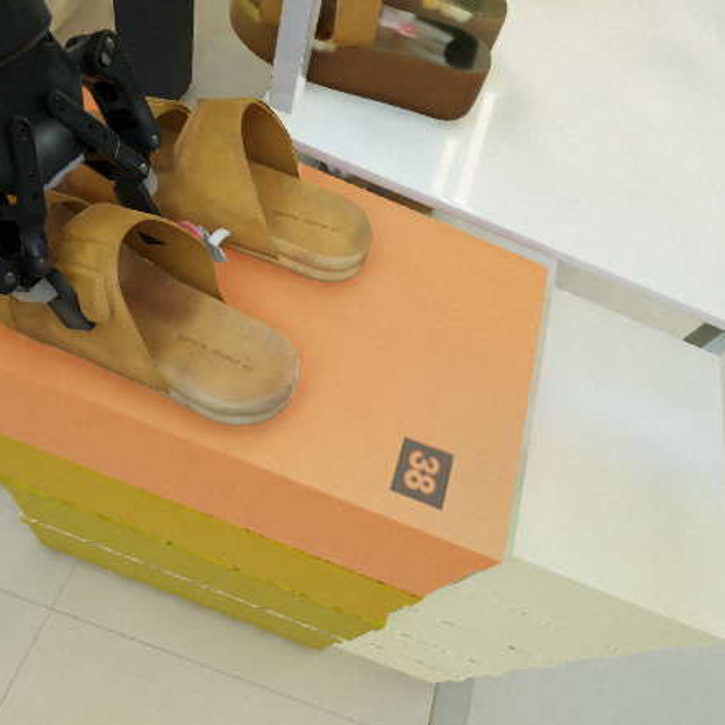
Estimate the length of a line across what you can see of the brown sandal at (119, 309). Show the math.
Real size: about 9.4 cm
Edge pixels: (95, 365), (161, 218)
Size in pixels = sqrt((161 - 95)^2 + (365 - 218)^2) = 161 px
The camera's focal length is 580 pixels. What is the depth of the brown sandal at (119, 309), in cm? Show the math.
Depth = focal length * real size / size in pixels = 580 * 9.4 / 161 = 33.9 cm
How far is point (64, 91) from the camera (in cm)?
27.6
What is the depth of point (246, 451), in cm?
35.9
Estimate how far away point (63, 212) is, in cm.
37.7
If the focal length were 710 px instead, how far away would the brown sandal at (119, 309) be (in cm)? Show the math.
Depth = focal length * real size / size in pixels = 710 * 9.4 / 161 = 41.5 cm
